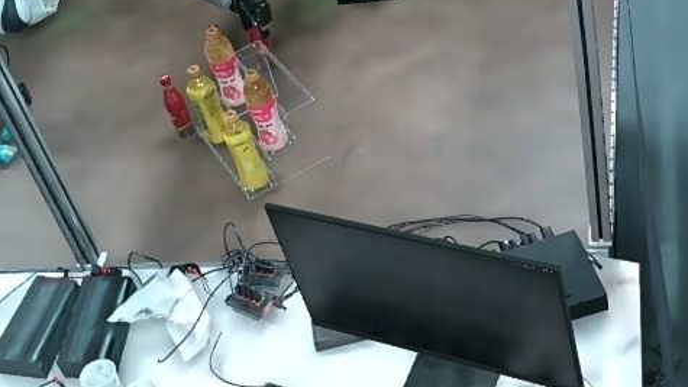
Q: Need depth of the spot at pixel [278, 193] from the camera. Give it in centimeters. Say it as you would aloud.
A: two hundred eighty centimetres
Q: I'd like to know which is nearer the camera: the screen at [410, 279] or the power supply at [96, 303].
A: the screen
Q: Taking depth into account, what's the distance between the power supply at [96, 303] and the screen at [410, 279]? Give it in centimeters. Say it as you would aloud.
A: eighty-six centimetres
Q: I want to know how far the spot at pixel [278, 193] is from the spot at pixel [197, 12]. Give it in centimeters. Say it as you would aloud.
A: eighty-five centimetres
